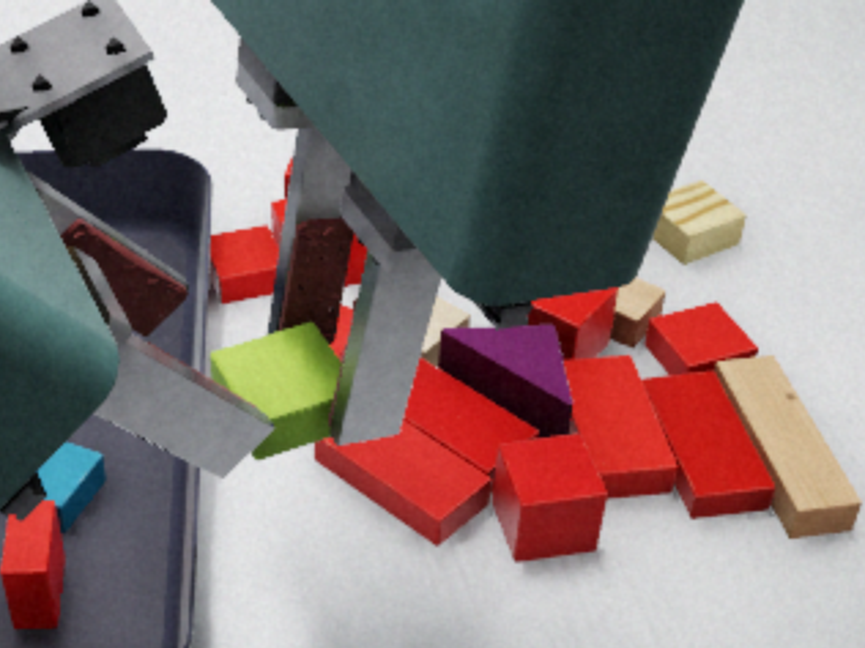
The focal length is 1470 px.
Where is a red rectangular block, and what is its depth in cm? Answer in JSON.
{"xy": [425, 471], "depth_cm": 50.3}
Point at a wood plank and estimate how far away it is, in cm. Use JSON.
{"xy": [748, 381], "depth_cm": 53.0}
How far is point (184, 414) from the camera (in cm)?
32.3
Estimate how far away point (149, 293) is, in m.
0.369
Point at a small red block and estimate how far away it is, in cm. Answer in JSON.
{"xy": [699, 343], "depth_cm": 54.8}
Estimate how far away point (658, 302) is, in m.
0.566
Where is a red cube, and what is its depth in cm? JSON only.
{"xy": [551, 482], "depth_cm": 47.7}
